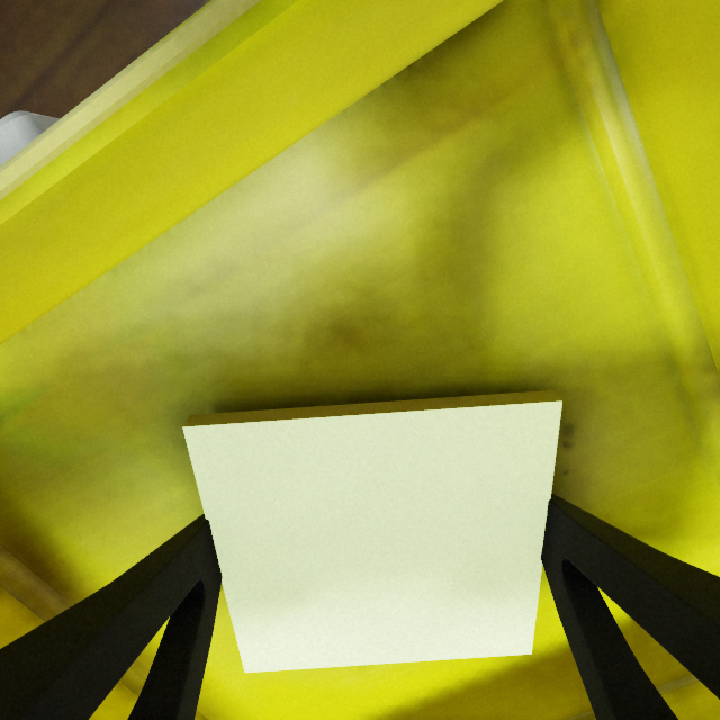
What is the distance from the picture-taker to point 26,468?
0.373 ft

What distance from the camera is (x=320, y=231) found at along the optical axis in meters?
0.093

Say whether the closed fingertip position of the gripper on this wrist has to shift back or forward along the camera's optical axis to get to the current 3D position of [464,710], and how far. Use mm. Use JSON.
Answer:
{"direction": "forward", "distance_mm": 38}

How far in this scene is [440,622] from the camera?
0.394 feet

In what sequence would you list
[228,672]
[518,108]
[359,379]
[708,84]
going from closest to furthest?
1. [708,84]
2. [518,108]
3. [359,379]
4. [228,672]

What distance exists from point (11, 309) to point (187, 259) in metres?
0.036

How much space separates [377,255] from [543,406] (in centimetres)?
4.5

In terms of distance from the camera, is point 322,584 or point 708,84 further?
point 322,584

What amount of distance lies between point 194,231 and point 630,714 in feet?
0.390

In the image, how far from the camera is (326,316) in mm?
100

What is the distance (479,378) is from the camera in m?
0.106

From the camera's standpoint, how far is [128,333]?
3.97 inches

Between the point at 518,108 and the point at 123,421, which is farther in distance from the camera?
the point at 123,421

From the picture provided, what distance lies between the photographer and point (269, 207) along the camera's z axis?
9.1cm

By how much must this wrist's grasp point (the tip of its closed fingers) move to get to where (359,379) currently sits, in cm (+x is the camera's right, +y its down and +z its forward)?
(-0.5, -3.5, -0.8)

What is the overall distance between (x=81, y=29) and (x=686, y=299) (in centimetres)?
25.4

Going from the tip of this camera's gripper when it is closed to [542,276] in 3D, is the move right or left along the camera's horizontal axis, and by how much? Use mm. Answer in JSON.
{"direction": "right", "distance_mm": 33}

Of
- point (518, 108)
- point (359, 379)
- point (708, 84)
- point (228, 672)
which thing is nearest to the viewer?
point (708, 84)

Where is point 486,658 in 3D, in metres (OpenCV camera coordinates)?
(0.038, 0.090, 0.142)

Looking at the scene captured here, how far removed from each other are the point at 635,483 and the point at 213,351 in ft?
0.350

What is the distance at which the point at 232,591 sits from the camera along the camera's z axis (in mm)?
114

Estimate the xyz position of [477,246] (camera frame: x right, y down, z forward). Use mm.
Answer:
(24, -23, 95)

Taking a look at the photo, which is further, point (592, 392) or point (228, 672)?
point (228, 672)

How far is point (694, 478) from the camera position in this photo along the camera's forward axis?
0.385 ft

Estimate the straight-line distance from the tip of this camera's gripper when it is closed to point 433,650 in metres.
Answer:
0.042

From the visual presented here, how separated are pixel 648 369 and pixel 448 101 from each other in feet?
0.236

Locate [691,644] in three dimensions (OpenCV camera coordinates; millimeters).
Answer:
(44, 38, 63)
